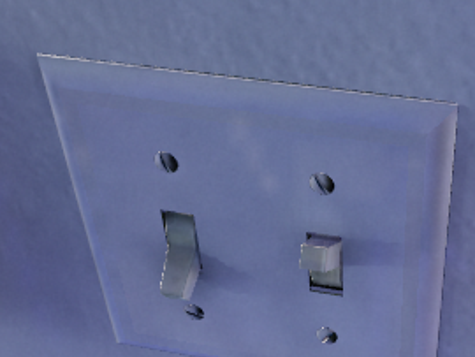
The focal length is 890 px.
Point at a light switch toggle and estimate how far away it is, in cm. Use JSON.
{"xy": [185, 243], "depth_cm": 27.3}
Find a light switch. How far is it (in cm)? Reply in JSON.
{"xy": [138, 169], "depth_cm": 25.7}
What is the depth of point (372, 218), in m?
0.248
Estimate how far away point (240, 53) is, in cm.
22.8
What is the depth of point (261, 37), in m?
0.224
